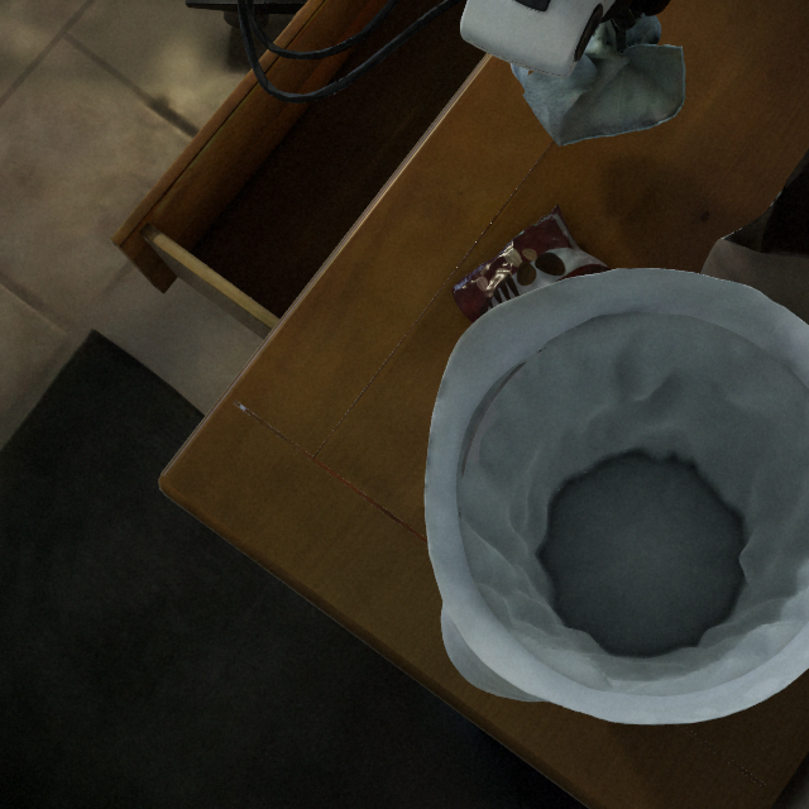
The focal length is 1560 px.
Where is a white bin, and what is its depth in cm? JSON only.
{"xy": [621, 568], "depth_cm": 110.1}
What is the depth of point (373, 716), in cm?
194.6
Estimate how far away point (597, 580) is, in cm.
109.9
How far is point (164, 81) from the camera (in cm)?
211.8
